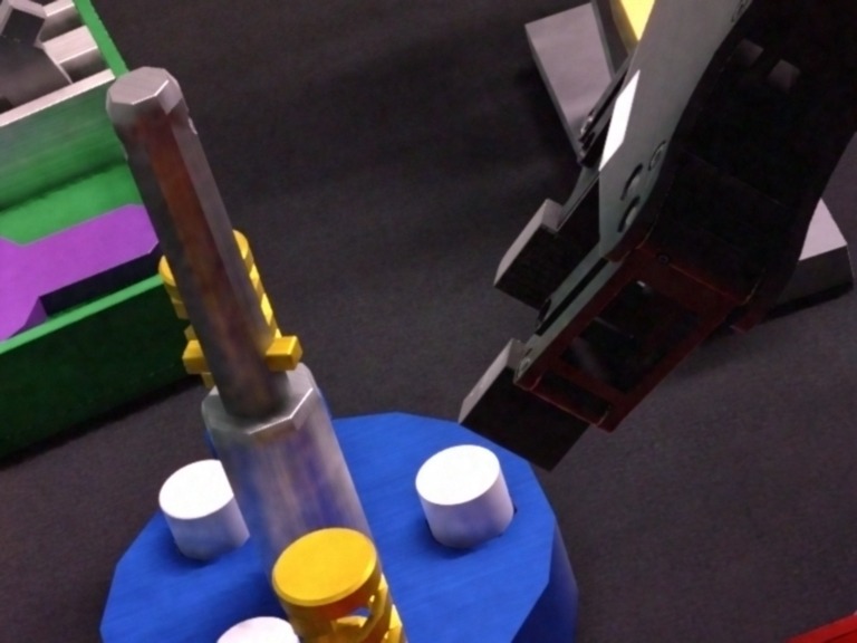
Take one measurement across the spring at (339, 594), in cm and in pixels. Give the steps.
Actual span: about 1.9 cm
Edge pixels: (285, 613), (383, 579)
Apparent span = sqrt((383 - 285)^2 + (613 - 579)^2) = 104 px
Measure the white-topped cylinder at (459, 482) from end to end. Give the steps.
Actual span: about 2.2 cm
Edge pixels: (448, 448), (480, 544)
Apparent span = sqrt((480 - 448)^2 + (544 - 448)^2) = 101 px
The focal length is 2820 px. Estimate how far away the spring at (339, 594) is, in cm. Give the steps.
Distance = focal length * actual span / apparent span = 2820 * 1.9 / 104 = 51.5 cm
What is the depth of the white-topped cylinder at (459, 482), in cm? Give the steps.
Distance = focal length * actual span / apparent span = 2820 * 2.2 / 101 = 61.4 cm
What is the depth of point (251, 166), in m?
0.765
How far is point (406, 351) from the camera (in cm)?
68.7
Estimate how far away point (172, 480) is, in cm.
61.3
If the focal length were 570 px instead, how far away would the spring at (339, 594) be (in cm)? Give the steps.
Distance = focal length * actual span / apparent span = 570 * 1.9 / 104 = 10.4 cm
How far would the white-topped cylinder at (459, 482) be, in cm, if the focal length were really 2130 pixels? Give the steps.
Distance = focal length * actual span / apparent span = 2130 * 2.2 / 101 = 46.4 cm
